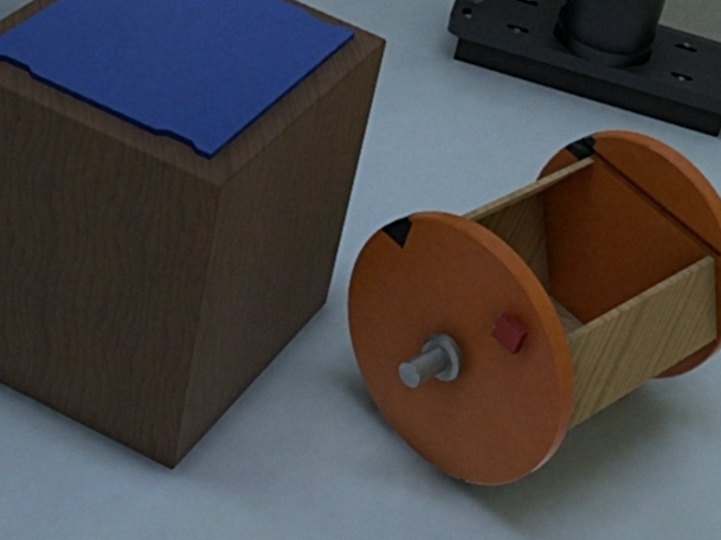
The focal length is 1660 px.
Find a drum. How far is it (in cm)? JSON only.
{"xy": [544, 265], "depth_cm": 87.6}
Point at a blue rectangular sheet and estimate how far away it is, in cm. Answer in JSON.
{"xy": [178, 45], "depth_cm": 71.7}
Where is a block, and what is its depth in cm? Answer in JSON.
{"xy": [51, 256], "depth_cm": 71.2}
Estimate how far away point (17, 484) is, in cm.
72.7
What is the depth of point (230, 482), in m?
0.76
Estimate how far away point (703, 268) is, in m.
0.80
